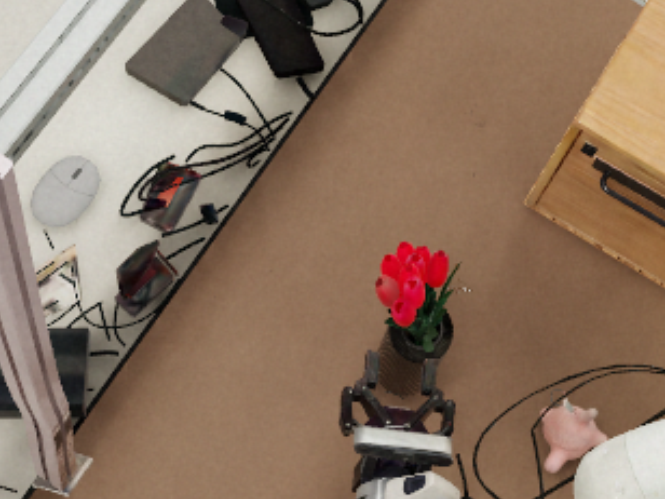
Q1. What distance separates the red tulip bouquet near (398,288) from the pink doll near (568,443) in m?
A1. ~0.40 m

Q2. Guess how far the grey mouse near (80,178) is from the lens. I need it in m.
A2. ~2.46 m

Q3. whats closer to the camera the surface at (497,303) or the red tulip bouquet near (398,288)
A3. the red tulip bouquet near (398,288)

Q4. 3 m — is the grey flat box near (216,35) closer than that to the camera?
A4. yes

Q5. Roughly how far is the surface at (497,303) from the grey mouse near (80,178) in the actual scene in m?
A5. ~0.66 m

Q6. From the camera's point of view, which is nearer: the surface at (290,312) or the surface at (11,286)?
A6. the surface at (11,286)

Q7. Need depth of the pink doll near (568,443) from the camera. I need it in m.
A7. ~2.34 m

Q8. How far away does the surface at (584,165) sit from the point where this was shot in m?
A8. ~2.33 m

